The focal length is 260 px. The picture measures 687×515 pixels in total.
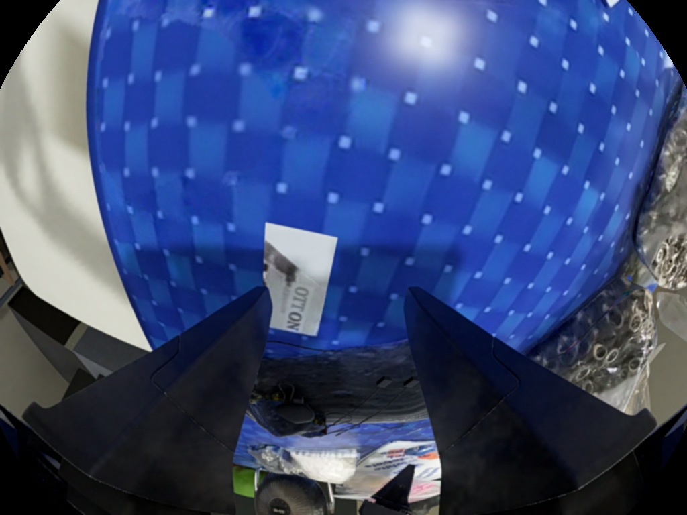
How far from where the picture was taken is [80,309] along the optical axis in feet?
0.677

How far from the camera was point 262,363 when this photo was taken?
179 mm

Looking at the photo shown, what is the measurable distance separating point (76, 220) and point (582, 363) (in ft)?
1.397

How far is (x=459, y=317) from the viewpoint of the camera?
61 mm

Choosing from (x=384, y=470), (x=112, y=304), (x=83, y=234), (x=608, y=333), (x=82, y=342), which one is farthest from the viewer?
(x=384, y=470)

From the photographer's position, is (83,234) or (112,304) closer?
(83,234)

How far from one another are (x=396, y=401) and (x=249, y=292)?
16.8 cm

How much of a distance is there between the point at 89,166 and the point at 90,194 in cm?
2.3

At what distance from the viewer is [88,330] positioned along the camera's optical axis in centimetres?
26.9

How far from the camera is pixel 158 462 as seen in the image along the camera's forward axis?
0.027 meters

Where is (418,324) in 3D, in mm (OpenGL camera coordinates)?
(21, -19, -71)

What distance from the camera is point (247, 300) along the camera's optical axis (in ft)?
0.234

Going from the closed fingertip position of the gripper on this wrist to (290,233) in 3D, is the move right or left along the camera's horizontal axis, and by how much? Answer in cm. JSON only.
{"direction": "left", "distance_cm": 2.2}

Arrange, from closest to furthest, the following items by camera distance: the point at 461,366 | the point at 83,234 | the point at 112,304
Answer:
the point at 461,366 → the point at 83,234 → the point at 112,304

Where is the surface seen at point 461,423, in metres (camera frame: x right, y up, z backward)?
(0.025, -0.036, -0.045)

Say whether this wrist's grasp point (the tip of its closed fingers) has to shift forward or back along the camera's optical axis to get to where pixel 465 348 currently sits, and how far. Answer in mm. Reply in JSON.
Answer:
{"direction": "back", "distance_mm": 39}

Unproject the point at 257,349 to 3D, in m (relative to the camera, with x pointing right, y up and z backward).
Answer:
(-0.025, -0.027, -0.072)

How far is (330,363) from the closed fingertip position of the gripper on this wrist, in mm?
110

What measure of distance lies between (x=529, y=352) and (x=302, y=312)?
19.5 centimetres

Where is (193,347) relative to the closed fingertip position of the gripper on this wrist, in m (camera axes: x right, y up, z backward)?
(-0.029, -0.006, 0.040)

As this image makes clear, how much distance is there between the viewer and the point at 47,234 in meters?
0.145

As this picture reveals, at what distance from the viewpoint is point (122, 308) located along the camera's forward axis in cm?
19.6

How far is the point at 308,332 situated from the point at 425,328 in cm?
10.3

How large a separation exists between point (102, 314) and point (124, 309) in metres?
0.056

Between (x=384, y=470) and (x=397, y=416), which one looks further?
(x=384, y=470)

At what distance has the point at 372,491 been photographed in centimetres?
38.4

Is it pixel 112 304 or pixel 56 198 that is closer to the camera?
pixel 56 198
